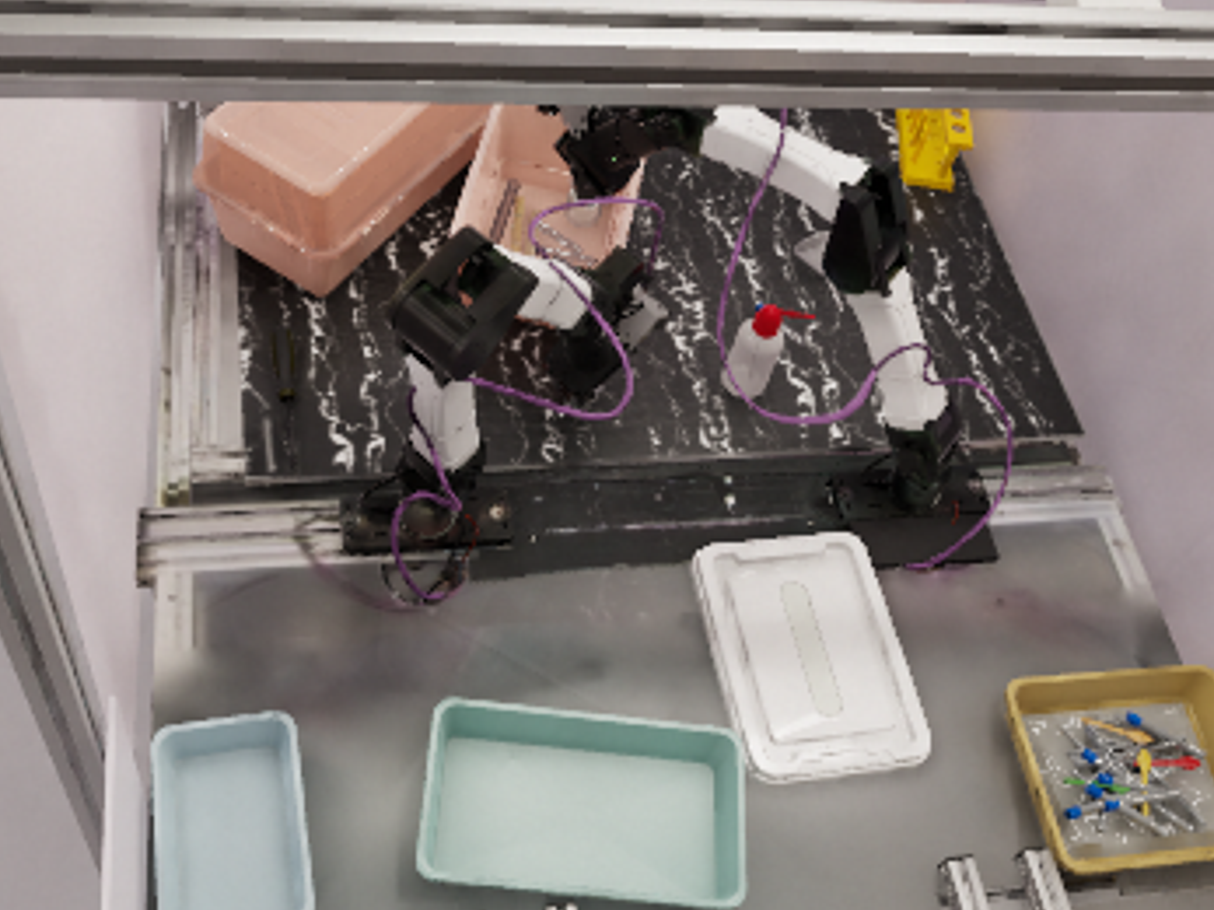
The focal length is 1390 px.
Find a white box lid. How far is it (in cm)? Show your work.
Position in the image: (816, 659)
Edges: (778, 539), (843, 776)
Span in the image = √((843 - 778)² + (776 - 539)²) = 246 px
Physical span ≈ 29.3 cm
Depth = focal length · physical span / span in the image = 1390 · 29.3 / 246 = 165.6 cm
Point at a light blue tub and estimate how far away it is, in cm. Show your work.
Position in the image: (222, 789)
Edges: (154, 837), (304, 822)
Span in the image = √((304 - 154)² + (837 - 822)²) = 151 px
Physical span ≈ 14.3 cm
Depth = focal length · physical span / span in the image = 1390 · 14.3 / 151 = 131.6 cm
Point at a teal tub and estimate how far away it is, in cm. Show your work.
Position in the image: (561, 810)
Edges: (423, 787), (744, 822)
Span in the image = √((744 - 423)² + (822 - 787)²) = 323 px
Physical span ≈ 33.1 cm
Depth = focal length · physical span / span in the image = 1390 · 33.1 / 323 = 142.4 cm
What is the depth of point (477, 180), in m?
1.797
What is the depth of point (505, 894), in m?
1.411
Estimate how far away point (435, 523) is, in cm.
158.6
